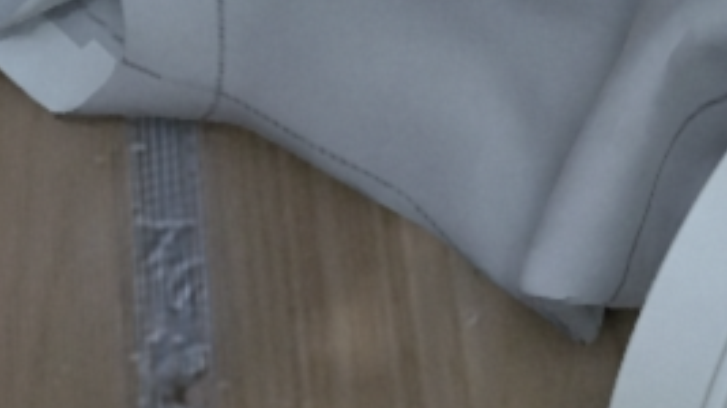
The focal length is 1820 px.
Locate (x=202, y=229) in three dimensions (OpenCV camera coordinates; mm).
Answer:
(-43, 7, 484)

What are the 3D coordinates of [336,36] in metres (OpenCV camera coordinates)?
(-0.007, -0.042, 0.457)

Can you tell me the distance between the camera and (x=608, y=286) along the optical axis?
405 millimetres

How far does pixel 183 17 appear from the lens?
47.3 cm

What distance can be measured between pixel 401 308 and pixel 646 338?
138 mm

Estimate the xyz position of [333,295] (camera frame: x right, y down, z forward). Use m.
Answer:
(-0.008, 0.023, 0.464)

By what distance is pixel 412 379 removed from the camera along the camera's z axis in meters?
0.447

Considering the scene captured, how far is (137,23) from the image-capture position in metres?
0.478

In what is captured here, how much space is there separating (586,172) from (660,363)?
8.0cm

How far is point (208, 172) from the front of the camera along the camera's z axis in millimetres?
492

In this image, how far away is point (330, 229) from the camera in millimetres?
473

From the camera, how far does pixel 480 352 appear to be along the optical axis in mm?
445

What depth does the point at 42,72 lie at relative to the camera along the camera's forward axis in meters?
0.520

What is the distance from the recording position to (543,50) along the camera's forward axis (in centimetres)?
46.0
